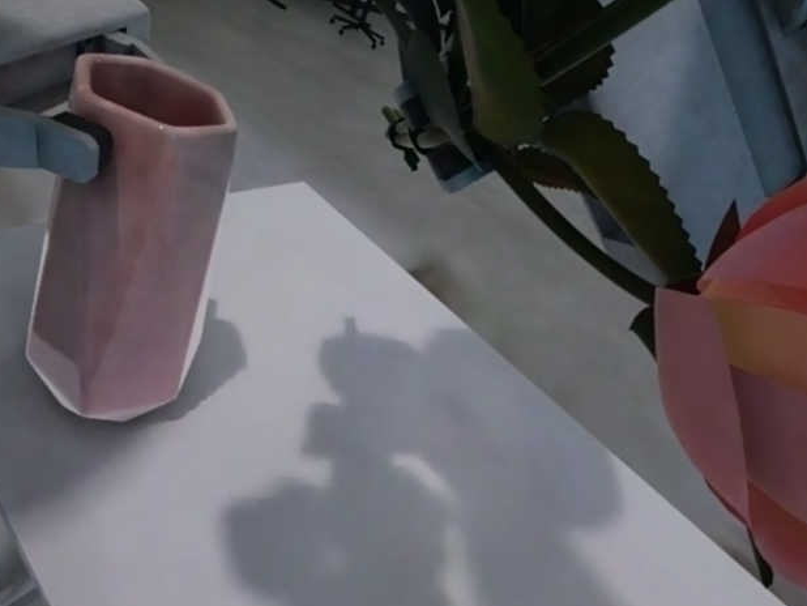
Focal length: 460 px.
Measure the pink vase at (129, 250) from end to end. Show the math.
True size ≈ 18.8 cm
Endpoints: (100, 418), (162, 64)
Size in the image = √((162 − 100)² + (418 − 64)²) = 359 px
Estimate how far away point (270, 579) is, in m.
0.252
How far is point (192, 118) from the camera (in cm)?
22.6
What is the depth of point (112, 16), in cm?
23.0
